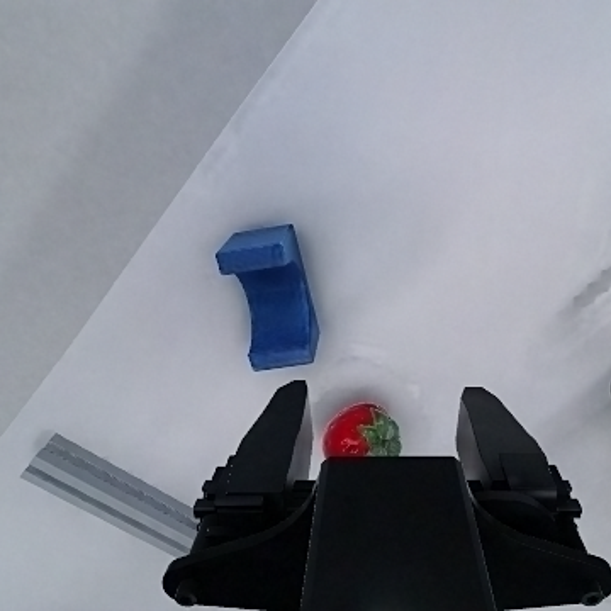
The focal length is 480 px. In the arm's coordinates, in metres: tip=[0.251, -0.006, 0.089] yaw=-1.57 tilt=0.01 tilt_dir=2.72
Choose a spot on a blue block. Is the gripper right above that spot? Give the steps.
Blue block: at (267, 277)
Going straight down, the gripper lands at: (382, 309)
Gap right in the image ≈ -0.054 m
Gap up in the image ≈ 0.021 m
Image right, in the arm's axes = (cos(yaw), sin(yaw)) = (cos(-1.57), sin(-1.57)) = (0.001, -1.000)
Image up, in the arm's axes = (-sin(yaw), cos(yaw)) = (1.000, 0.001)
Move = gap right × image right + gap up × image up = -0.054 × (0.001, -1.000) + 0.021 × (1.000, 0.001) = (0.021, 0.054) m
Target = tip + move = (0.251, -0.006) + (0.021, 0.054) = (0.272, 0.048) m
Distance to move = √(0.021² + 0.054²) = 0.058 m
Lined up (within 0.02 m)? 0.058 ≥ 0.02, so no
